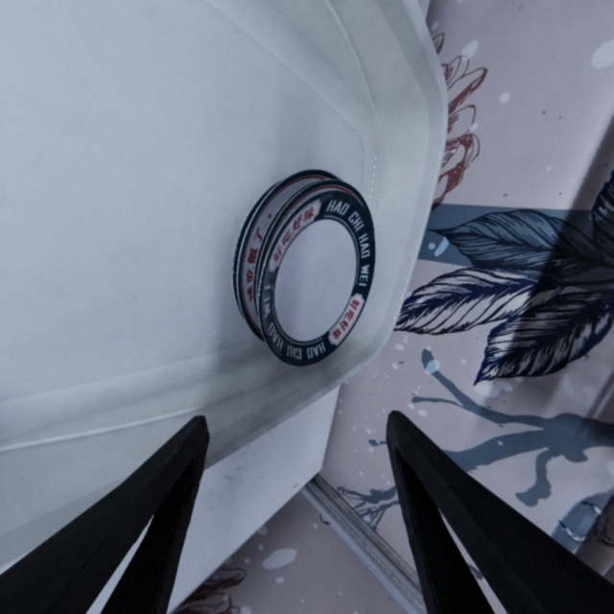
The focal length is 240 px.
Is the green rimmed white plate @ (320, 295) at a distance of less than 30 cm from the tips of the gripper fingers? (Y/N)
Y

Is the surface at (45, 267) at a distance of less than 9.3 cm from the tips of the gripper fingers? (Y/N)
N

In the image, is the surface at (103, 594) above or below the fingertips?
below

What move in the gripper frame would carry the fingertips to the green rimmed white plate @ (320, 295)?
right: 2.5 cm / down: 1.7 cm / forward: 17.4 cm

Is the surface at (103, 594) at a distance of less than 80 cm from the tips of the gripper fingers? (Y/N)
Y

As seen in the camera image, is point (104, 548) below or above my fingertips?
below

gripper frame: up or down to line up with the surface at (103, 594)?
down

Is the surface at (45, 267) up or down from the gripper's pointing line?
up

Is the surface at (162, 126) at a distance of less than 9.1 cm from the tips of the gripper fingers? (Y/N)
N

